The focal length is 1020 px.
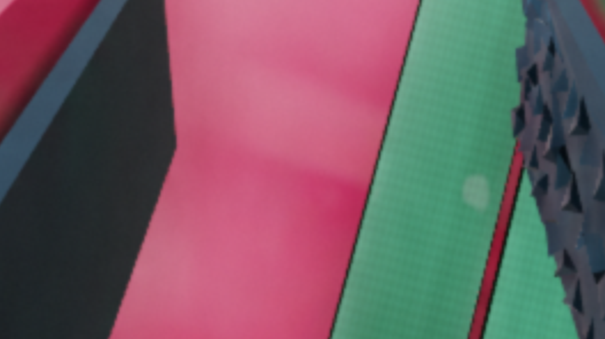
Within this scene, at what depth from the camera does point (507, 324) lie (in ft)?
0.390

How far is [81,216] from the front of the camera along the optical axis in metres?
0.066

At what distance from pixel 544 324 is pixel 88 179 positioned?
68mm

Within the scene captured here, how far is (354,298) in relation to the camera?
0.391 ft

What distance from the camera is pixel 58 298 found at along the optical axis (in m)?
0.062

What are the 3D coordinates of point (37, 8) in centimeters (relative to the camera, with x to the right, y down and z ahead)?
(-2.0, -1.2, 7.7)

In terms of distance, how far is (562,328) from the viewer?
11.8 cm

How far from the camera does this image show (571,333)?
0.118m

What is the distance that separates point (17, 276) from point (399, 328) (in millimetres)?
70

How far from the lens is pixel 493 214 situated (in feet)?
0.393

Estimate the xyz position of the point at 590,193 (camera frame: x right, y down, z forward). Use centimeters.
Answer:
(1.9, 0.2, 6.6)

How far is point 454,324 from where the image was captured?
119 millimetres

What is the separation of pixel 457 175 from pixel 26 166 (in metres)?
0.073

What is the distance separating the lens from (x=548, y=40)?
0.077 m

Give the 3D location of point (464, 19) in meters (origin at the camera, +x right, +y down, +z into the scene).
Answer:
(0.019, -0.018, 0.121)
